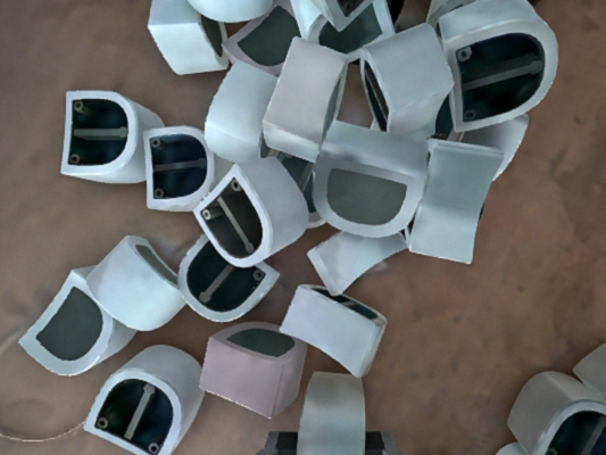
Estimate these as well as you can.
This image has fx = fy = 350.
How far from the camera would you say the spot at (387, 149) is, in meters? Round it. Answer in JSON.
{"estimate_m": 0.15}
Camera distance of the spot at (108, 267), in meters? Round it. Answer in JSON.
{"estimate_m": 0.18}
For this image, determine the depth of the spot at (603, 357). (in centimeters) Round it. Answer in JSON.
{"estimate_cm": 19}
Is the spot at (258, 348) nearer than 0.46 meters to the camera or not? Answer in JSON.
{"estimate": true}
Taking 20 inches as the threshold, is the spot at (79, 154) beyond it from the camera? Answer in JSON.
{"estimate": false}
